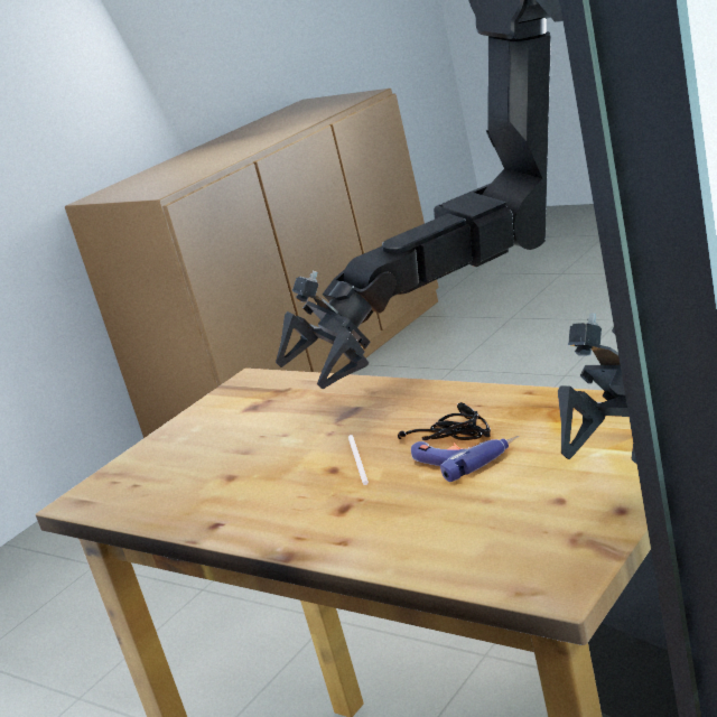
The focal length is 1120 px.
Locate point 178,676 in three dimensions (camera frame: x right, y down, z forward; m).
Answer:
(-0.392, 0.693, 2.435)

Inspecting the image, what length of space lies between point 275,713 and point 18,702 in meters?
0.637

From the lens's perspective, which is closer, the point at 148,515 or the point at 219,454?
the point at 148,515

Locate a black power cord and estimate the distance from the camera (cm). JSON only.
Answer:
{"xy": [455, 427], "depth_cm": 154.7}

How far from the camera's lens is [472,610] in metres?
1.208

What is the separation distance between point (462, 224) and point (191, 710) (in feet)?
3.985

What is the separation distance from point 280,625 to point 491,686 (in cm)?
56.0

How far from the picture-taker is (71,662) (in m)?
2.580

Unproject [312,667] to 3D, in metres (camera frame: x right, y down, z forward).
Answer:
(-0.098, 0.651, 2.353)

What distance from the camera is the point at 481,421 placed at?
1.594m

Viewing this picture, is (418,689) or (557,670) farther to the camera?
(418,689)

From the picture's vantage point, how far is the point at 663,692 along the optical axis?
5.958 feet

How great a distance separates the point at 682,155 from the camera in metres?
0.817

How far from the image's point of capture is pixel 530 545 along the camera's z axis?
1278mm

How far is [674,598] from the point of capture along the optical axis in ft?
3.242

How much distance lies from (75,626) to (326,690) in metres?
0.768

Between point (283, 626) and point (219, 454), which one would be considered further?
point (283, 626)

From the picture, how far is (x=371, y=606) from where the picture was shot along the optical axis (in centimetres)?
137.1

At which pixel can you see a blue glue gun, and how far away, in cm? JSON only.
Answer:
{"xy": [459, 459], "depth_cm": 145.3}
